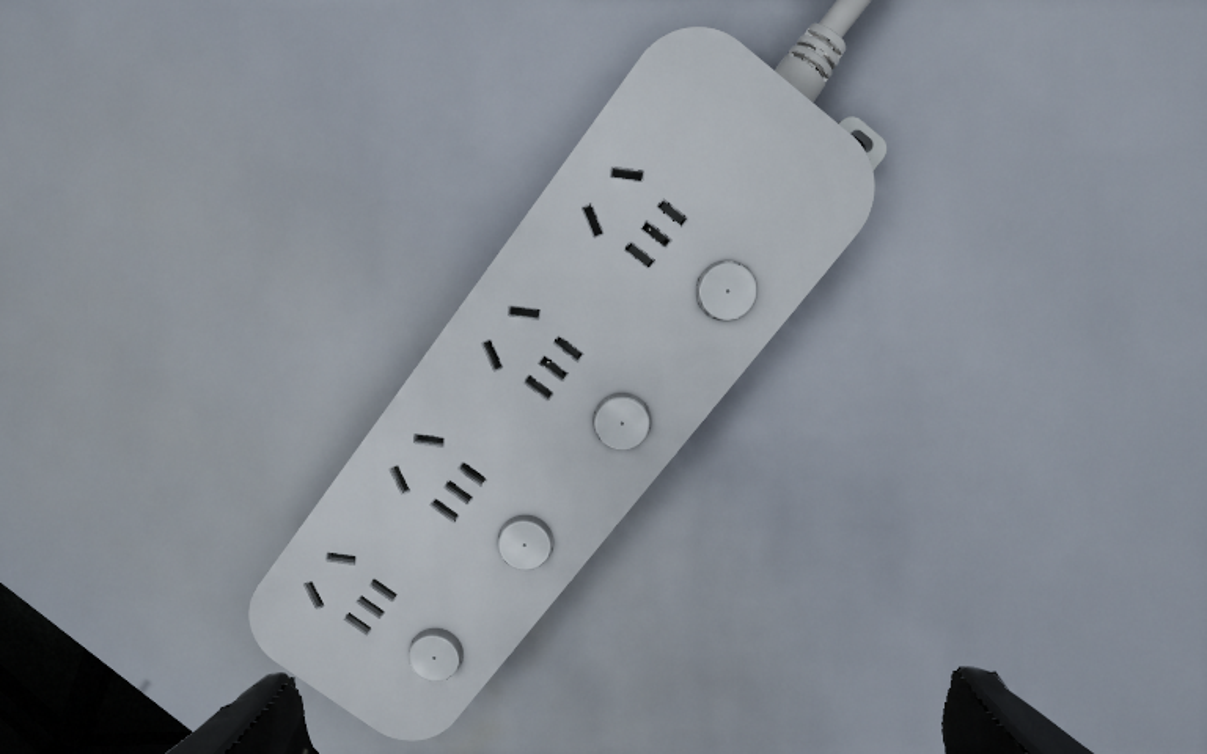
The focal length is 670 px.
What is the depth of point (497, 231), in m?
0.194
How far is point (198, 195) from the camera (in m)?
0.196
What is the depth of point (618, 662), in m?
0.218
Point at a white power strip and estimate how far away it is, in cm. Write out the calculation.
Location: (395, 558)
Endpoints: (342, 707), (832, 29)
Size in pixels = sqrt((832 - 342)^2 + (707 - 29)^2) = 837 px
Real size: about 22.0 cm
Depth = focal length * real size / size in pixels = 670 * 22.0 / 837 = 17.6 cm
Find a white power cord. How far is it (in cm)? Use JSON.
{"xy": [840, 11], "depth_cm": 16.1}
